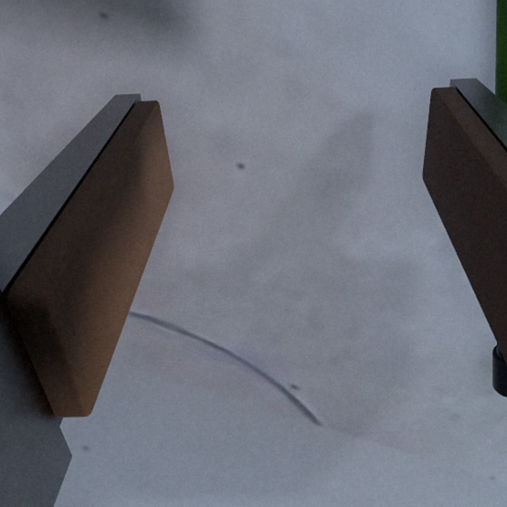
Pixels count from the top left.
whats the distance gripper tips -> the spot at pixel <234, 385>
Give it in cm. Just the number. 9.3
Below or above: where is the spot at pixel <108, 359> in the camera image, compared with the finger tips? below
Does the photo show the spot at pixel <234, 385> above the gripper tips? no
